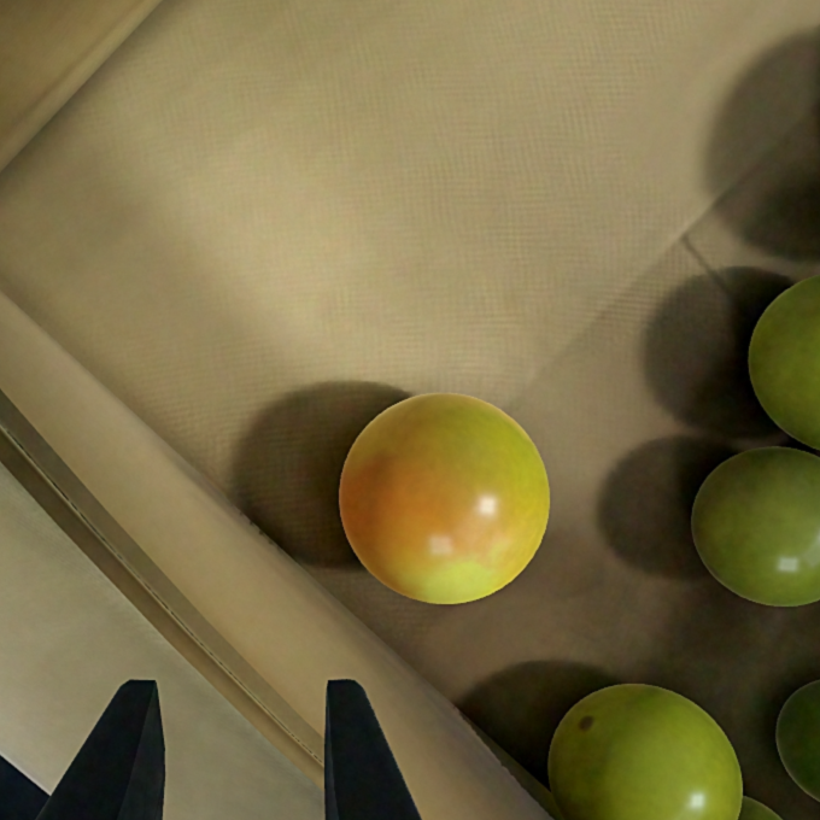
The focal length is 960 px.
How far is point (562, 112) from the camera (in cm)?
24.2
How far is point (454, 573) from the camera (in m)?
0.207
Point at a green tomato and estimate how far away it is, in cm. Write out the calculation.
Location: (774, 505)
Endpoints: (779, 447), (779, 606)
Size in the image = 606 - 447 = 159 px
True size ~ 3.8 cm
Depth = focal length * true size / size in the image = 960 * 3.8 / 159 = 22.9 cm
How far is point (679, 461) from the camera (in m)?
0.254
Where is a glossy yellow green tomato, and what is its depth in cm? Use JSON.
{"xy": [659, 816], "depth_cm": 21.6}
